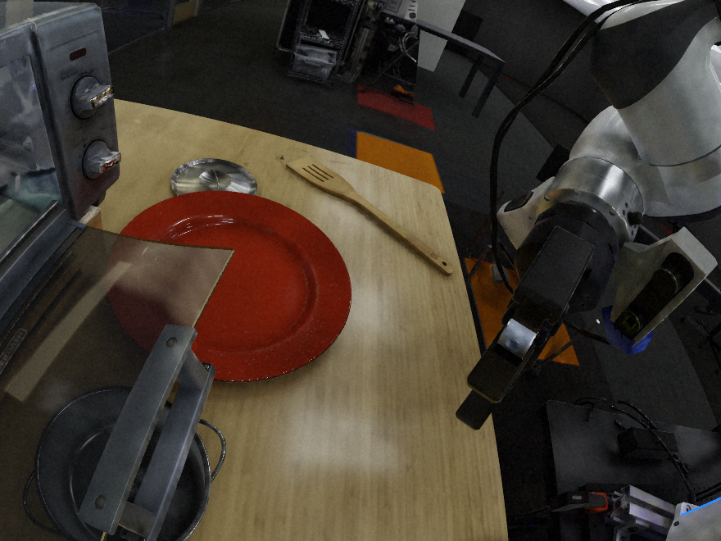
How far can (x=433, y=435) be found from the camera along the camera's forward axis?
348mm

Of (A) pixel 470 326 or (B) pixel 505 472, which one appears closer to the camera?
(A) pixel 470 326

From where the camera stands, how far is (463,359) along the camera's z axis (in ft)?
1.42

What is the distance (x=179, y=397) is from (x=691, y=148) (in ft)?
1.30

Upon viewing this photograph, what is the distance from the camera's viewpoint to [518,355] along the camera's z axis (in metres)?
0.19

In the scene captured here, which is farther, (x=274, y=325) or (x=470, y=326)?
(x=470, y=326)

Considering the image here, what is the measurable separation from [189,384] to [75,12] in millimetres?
298

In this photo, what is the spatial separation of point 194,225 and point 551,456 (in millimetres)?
549

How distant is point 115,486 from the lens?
0.14 meters

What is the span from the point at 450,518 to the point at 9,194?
0.52 meters

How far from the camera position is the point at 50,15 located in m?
0.17

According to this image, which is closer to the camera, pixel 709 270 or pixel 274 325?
pixel 709 270

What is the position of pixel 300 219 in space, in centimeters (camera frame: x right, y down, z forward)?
(-7.4, -6.3, 46.5)

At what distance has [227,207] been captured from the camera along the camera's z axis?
0.44 m

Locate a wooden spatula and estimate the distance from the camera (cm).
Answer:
(324, 179), 58.0 cm

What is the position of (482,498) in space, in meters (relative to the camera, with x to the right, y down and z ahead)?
(0.119, 0.218, 0.313)

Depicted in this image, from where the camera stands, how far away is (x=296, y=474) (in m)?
0.28

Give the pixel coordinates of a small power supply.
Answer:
[635,441]

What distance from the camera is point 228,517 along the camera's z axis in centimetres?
23.5
